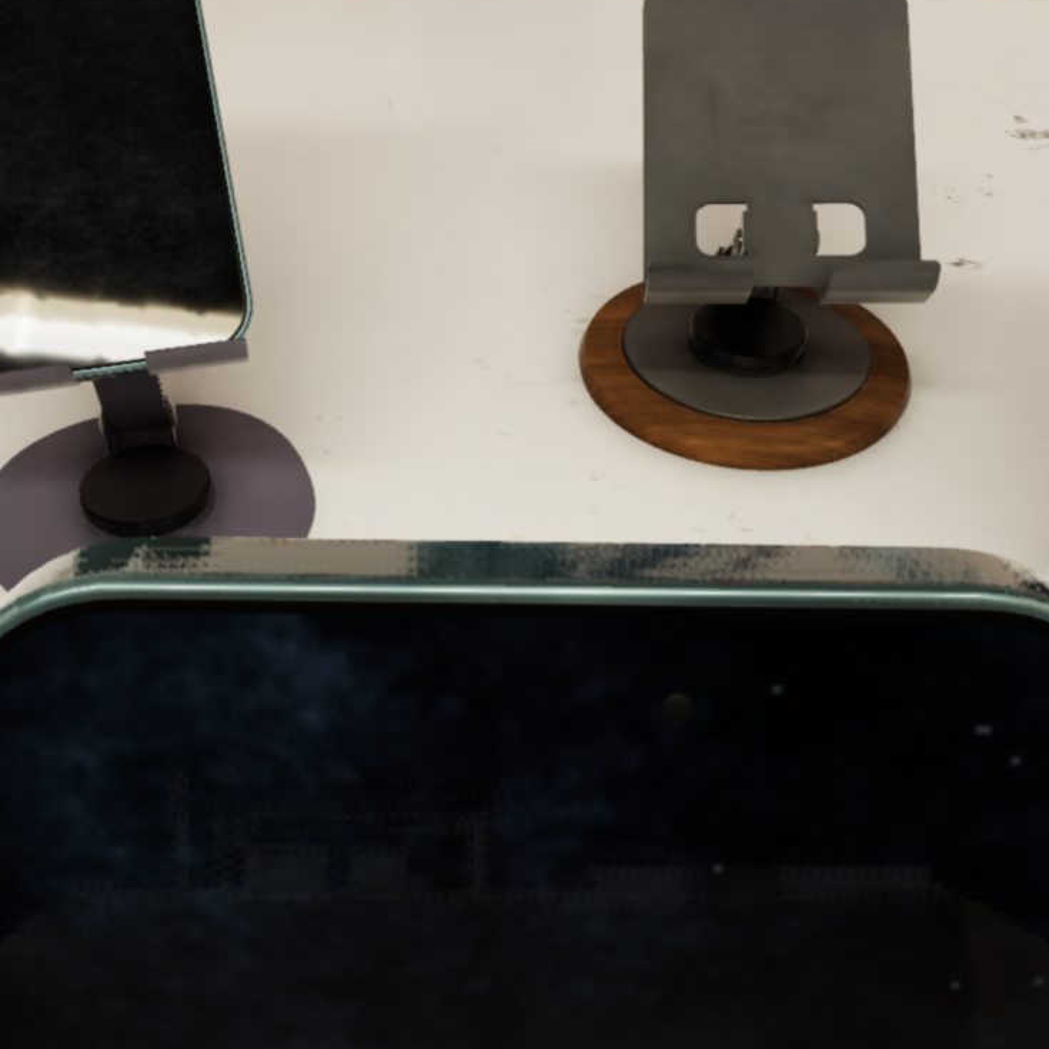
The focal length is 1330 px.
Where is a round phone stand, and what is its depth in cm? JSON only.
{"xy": [785, 354], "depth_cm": 37.0}
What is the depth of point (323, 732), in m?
0.075
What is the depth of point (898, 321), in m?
0.410
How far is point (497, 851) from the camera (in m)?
0.078
